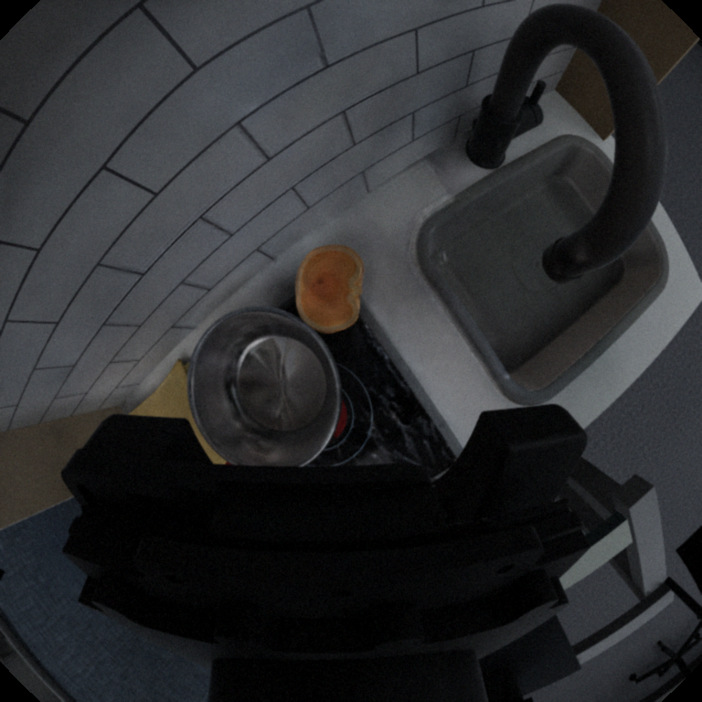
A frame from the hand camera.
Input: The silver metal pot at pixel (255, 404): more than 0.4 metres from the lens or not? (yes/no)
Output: no
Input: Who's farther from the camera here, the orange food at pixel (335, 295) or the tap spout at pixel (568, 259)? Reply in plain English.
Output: Of the orange food at pixel (335, 295) and the tap spout at pixel (568, 259), the more distant from the viewpoint is the orange food.
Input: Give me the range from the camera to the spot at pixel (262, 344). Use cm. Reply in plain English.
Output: Seen from the camera, the spot at pixel (262, 344) lies at a depth of 26.3 centimetres.
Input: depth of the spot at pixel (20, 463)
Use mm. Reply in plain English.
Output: Measured from the camera, the spot at pixel (20, 463) is 151 millimetres away.
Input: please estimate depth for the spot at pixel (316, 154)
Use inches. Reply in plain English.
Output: The spot at pixel (316, 154) has a depth from the camera of 6.6 inches.
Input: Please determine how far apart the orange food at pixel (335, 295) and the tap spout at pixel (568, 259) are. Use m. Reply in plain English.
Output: The vector from the orange food at pixel (335, 295) to the tap spout at pixel (568, 259) has a length of 0.149 metres.
